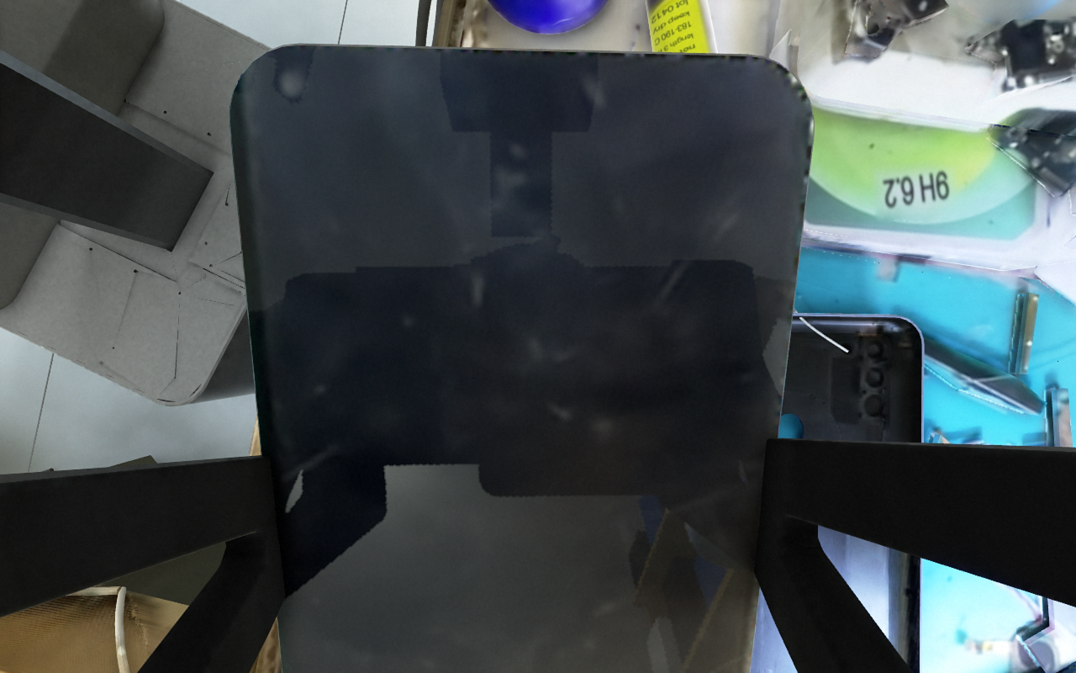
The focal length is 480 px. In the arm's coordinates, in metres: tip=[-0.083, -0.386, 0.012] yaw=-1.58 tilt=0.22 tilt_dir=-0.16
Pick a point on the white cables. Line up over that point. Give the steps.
White cables: pixel (123, 658)
Spot straight below the gripper: (521, 418)
Error right in the image ≈ -0.202 m
Error up in the image ≈ -0.133 m
Image right, in the arm's axes = (cos(yaw), sin(yaw)) = (cos(-1.58), sin(-1.58)) = (-0.009, -1.000)
Image up, in the arm's axes = (-sin(yaw), cos(yaw)) = (1.000, -0.009)
Move = error right · image right + error up · image up = -0.202 · (-0.009, -1.000) + (-0.133) · (1.000, -0.009) = (-0.131, 0.203) m
New position = tip + move = (-0.083, -0.386) + (-0.131, 0.203) = (-0.214, -0.183) m
Distance to move = √((-0.131)² + 0.203²) = 0.242 m
Lined up already (within 0.02 m)? 0.242 ≥ 0.02, so no
